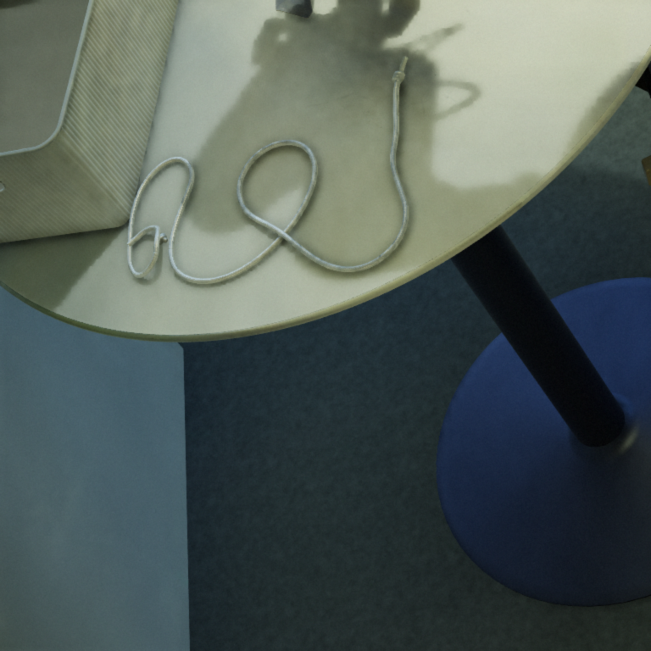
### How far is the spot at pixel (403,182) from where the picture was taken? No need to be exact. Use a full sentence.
The spot at pixel (403,182) appears at a camera distance of 2.0 meters.

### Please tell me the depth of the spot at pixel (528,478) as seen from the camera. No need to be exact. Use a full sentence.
Measured from the camera, the spot at pixel (528,478) is 3.1 meters away.

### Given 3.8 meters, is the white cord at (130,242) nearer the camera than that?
Yep

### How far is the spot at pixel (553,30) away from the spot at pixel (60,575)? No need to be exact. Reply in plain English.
Straight-line distance, the spot at pixel (553,30) to the spot at pixel (60,575): 1.2 meters.

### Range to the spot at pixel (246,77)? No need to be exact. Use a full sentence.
The photo places the spot at pixel (246,77) at a depth of 2.2 meters.

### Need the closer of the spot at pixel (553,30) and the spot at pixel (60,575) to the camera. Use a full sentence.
From the camera's viewpoint, the closer of the spot at pixel (553,30) and the spot at pixel (60,575) is the spot at pixel (553,30).

